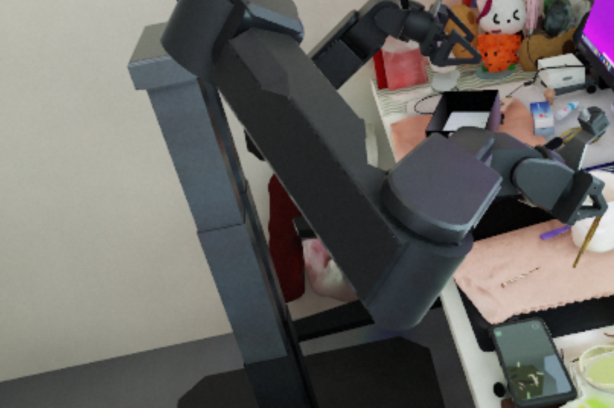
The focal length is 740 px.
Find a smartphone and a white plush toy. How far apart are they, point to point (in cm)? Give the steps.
Smartphone: at (523, 360), depth ≈ 96.6 cm
White plush toy: at (503, 12), depth ≈ 169.9 cm
Offset in the image plane ≈ 67.5 cm
Depth offset = 169.9 - 96.6 = 73.3 cm
Straight-line distance = √(offset in the image plane² + depth offset²) = √(67.5² + 73.3²) = 99.6 cm
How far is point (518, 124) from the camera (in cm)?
152.8
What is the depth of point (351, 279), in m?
0.597
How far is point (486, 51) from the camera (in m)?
1.734
